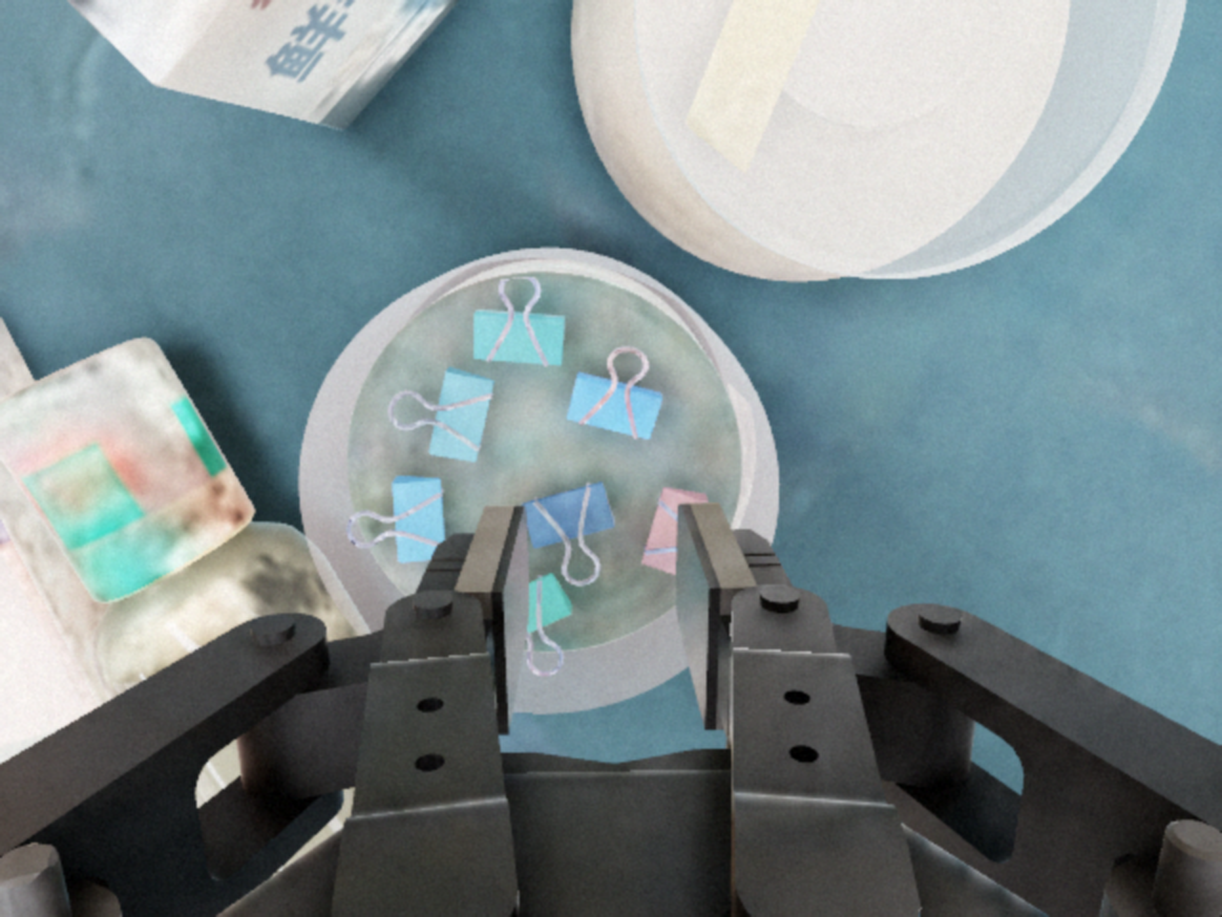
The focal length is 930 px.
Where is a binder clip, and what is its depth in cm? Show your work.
Location: (608, 411)
Edge pixels: (576, 378), (662, 400)
Apparent size = sqrt((662 - 576)^2 + (400 - 378)^2) = 89 px
Actual size: about 1.9 cm
Distance from the camera = focal length * actual size / apparent size = 930 * 1.9 / 89 = 19.9 cm
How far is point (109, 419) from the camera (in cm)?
20.8
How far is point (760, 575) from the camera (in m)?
0.138
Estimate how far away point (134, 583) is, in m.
0.214
